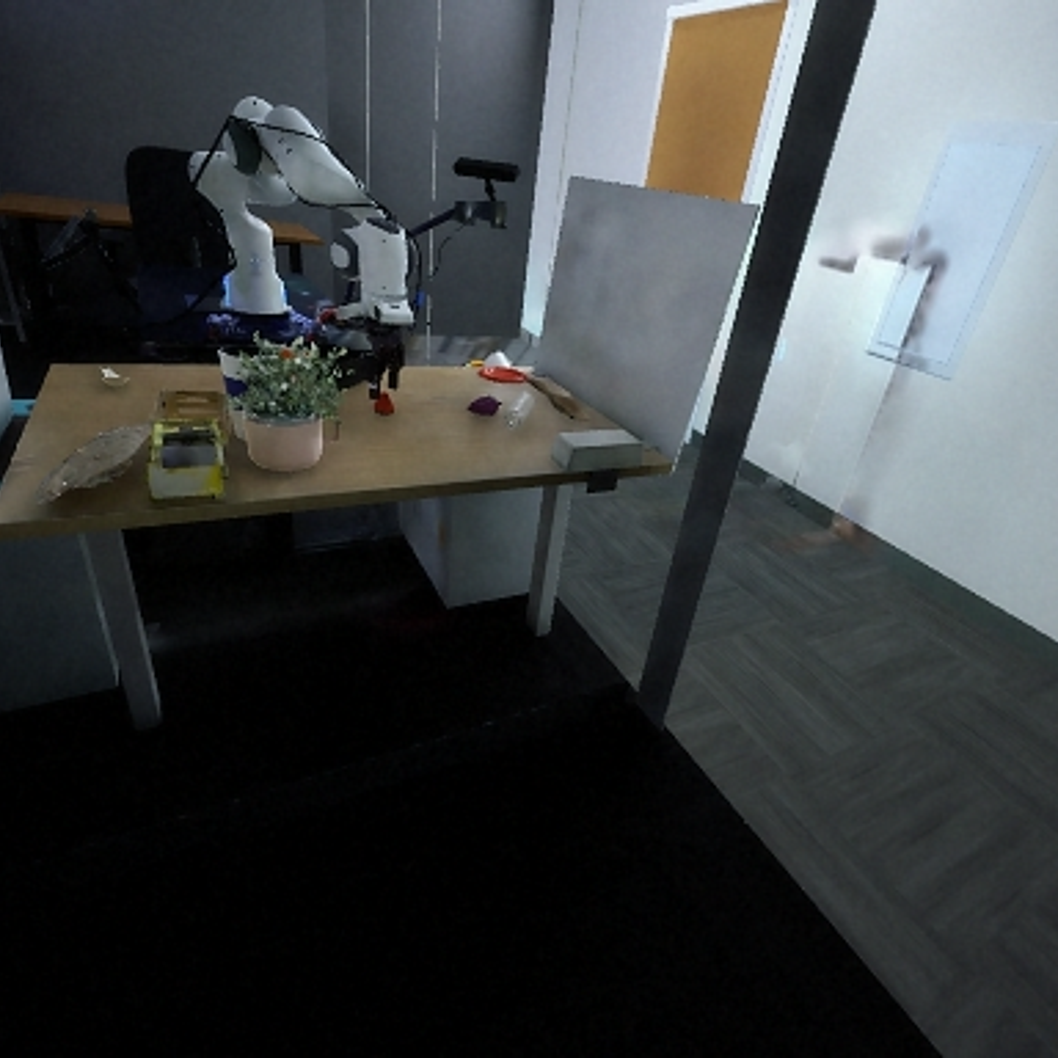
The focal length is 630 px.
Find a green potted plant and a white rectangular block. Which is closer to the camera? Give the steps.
Green potted plant: at (279, 384), depth ~ 104.1 cm
White rectangular block: at (593, 453), depth ~ 128.3 cm
Depths: 104.1 < 128.3
Closer to the camera: green potted plant
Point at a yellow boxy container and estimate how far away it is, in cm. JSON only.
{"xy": [177, 467], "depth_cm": 90.9}
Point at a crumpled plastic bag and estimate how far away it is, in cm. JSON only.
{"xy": [108, 450], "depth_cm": 91.5}
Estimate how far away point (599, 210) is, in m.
1.627
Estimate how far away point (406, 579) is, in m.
2.114
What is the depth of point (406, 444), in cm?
127.8
